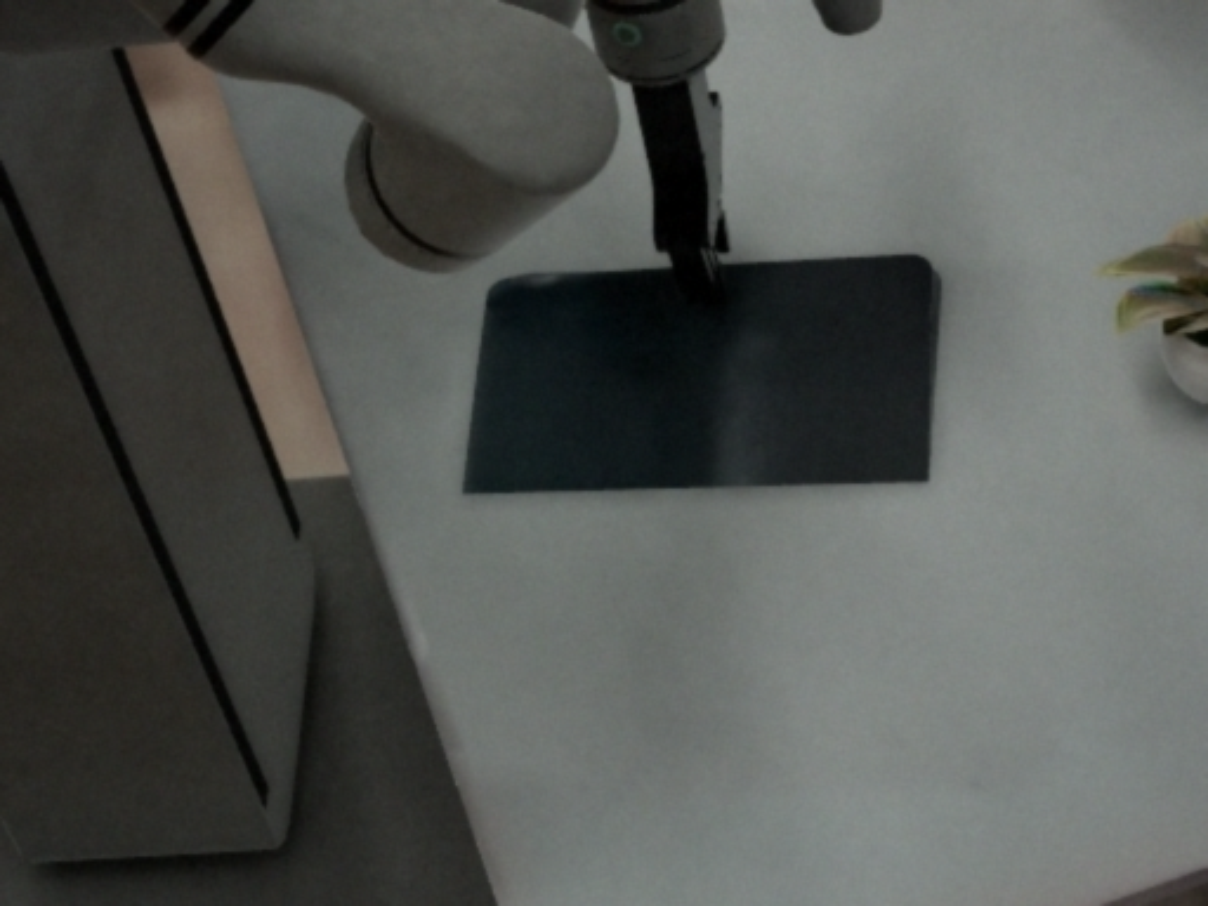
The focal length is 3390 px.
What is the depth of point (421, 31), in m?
1.166
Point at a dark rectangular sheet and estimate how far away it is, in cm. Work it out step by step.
Position in the image: (826, 331)
Edges: (476, 380), (936, 368)
Size in pixels = √((936 − 476)² + (380 − 368)²) = 460 px
Real size ≈ 21.2 cm
Distance = focal length × real size / size in pixels = 3390 × 21.2 / 460 = 156.2 cm
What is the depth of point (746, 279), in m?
1.575
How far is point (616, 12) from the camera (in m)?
1.399
